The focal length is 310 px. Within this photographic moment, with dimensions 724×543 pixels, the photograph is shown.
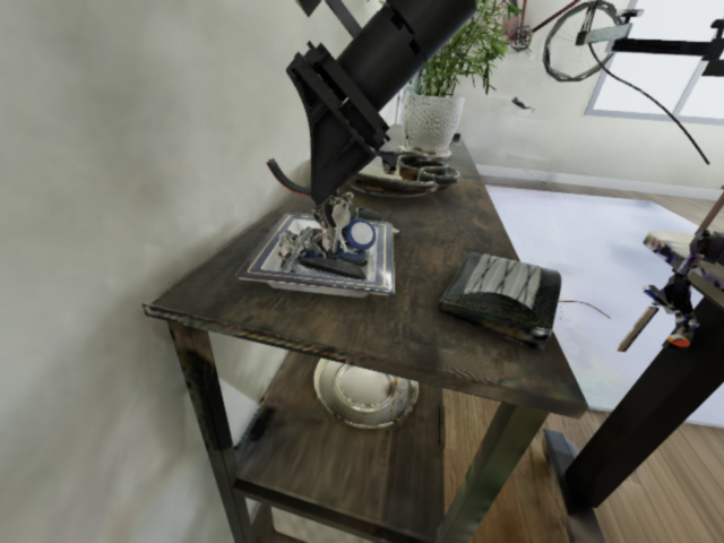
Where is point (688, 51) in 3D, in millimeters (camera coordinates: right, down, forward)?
(611, -414, 618)

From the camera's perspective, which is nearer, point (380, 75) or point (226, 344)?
point (380, 75)

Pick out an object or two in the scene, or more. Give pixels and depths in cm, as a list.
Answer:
- keys [358,234]: 34.5 cm
- oval ceramic bowl [413,172]: 60.6 cm
- black wallet [523,316]: 26.4 cm
- potted plant [430,132]: 88.9 cm

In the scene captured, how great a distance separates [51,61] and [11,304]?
146 millimetres

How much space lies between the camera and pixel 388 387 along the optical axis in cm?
61.7

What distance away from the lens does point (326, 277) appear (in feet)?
0.928

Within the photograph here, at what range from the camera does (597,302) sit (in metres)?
1.740

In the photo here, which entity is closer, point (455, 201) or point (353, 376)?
point (455, 201)

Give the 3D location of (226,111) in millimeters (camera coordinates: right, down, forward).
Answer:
(-150, -177, 334)

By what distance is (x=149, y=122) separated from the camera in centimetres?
24.2

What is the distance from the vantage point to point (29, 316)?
0.185 m

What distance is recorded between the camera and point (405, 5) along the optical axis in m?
0.235

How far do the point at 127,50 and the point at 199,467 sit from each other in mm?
473

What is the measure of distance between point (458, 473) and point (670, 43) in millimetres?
1090

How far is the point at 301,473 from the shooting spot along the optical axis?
1.541 feet

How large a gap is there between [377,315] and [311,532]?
58.2 centimetres

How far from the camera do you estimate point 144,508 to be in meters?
0.320

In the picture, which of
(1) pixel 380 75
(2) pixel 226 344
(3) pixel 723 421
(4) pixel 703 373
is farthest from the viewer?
(3) pixel 723 421
